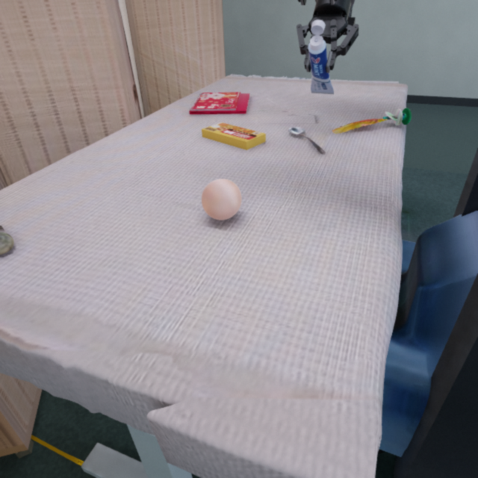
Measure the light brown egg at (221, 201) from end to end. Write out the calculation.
True span ≈ 6.2 cm
Edge pixels: (221, 179), (221, 220)
Span in pixels = 220 - 179 = 41 px
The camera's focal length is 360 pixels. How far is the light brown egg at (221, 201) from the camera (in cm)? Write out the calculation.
Distance from the camera = focal length · true span / span in pixels = 360 · 6.2 / 41 = 54.4 cm
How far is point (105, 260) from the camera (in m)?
0.50
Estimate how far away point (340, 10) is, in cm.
76.3
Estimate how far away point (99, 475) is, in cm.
96.5
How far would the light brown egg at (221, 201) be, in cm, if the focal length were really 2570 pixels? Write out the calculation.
Distance from the camera = focal length · true span / span in pixels = 2570 · 6.2 / 41 = 388.6 cm
